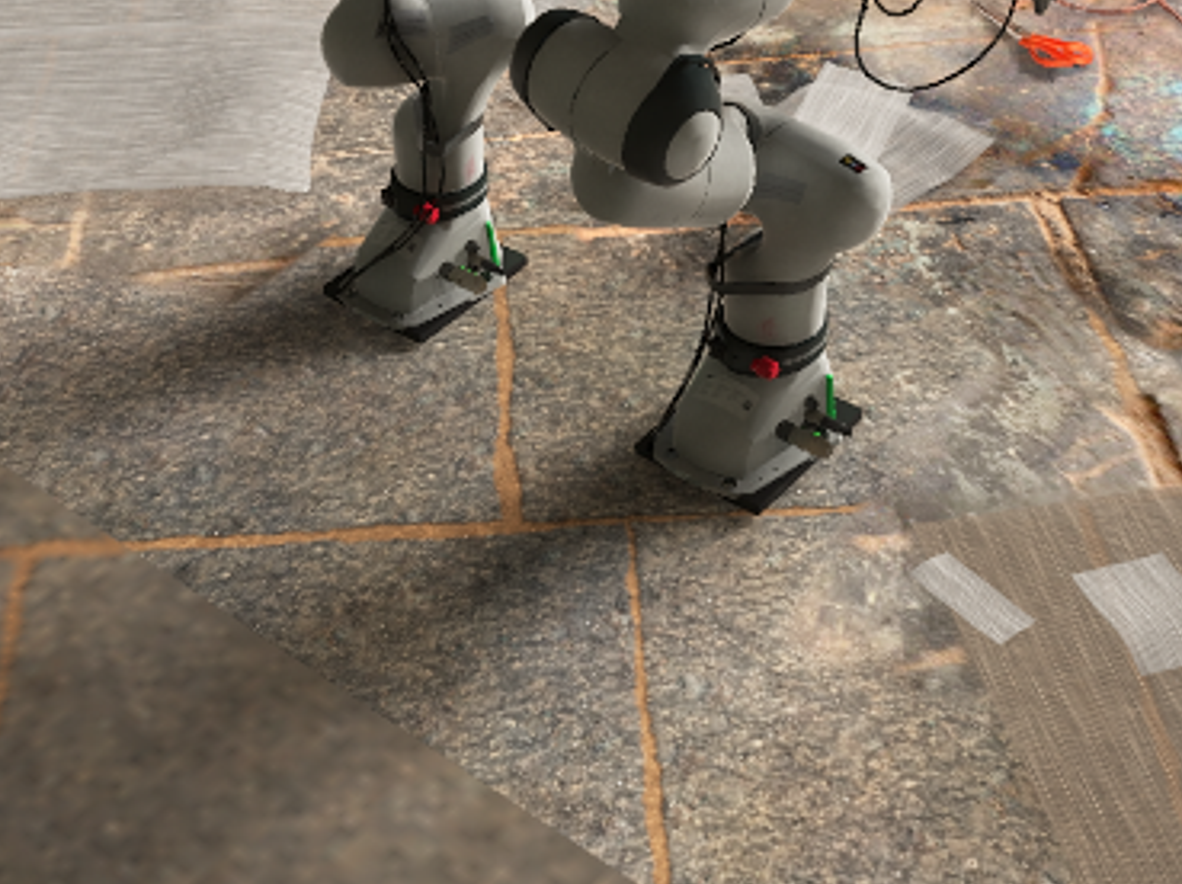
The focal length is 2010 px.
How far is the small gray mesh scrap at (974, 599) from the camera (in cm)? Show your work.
Actual span ~ 12.5 cm
Endpoints: (924, 560), (1018, 634)
Apparent span = sqrt((1018 - 924)**2 + (634 - 560)**2) = 120 px
Depth = focal length * actual span / apparent span = 2010 * 12.5 / 120 = 209.4 cm
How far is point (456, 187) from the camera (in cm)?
246.3
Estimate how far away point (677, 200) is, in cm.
191.0
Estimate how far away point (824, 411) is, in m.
2.257
